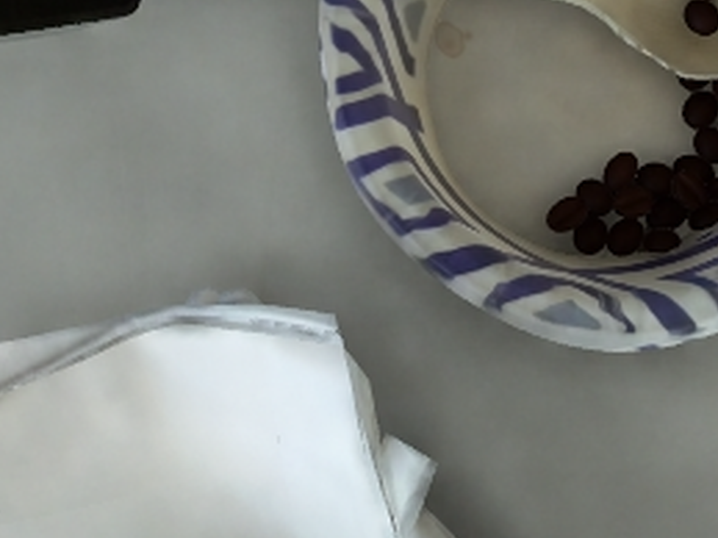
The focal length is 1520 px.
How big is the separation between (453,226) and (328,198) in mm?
49

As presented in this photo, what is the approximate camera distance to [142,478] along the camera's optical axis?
31.6 centimetres

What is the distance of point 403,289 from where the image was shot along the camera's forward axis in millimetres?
412

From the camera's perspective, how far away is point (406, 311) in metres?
0.411

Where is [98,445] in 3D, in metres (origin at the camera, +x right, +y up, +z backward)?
(-0.053, -0.036, -0.311)

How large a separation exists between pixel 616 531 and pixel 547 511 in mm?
19

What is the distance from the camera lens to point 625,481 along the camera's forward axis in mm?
405

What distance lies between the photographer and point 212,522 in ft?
1.059

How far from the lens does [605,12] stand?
399 millimetres

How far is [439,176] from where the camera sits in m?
0.405

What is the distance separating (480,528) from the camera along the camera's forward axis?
1.318 feet

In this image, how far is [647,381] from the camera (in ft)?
1.344

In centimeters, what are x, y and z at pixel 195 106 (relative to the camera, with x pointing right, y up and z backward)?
(-4.5, 4.4, -41.8)

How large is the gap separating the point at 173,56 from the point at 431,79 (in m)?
0.071

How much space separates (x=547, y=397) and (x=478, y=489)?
0.102ft

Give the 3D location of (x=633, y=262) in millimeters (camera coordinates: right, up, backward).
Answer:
(74, 2, -406)
